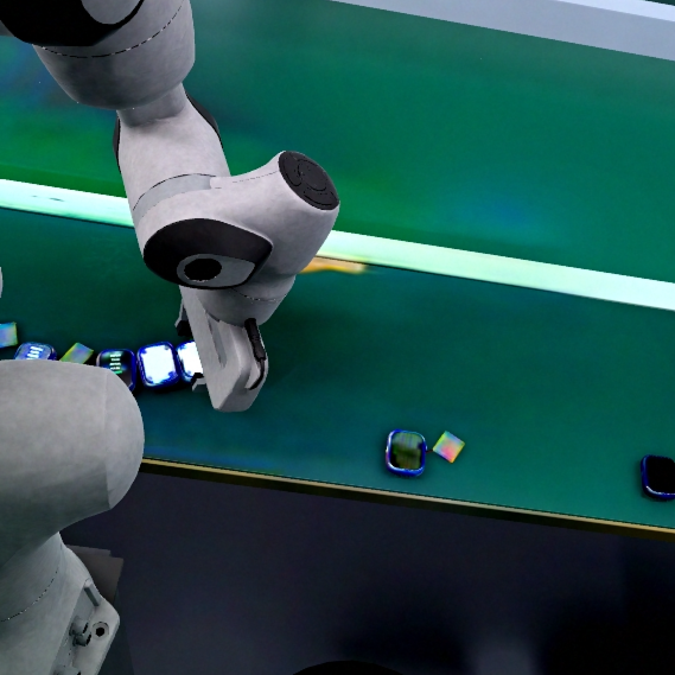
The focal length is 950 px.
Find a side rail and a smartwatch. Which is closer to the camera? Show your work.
Side rail: at (523, 269), depth ≈ 121.4 cm
Smartwatch: at (165, 373), depth ≈ 103.3 cm
Compare the depths: 103.3 < 121.4
Closer: smartwatch
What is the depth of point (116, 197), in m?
1.179
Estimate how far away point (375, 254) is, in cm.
119.1
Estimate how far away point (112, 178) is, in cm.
120.1
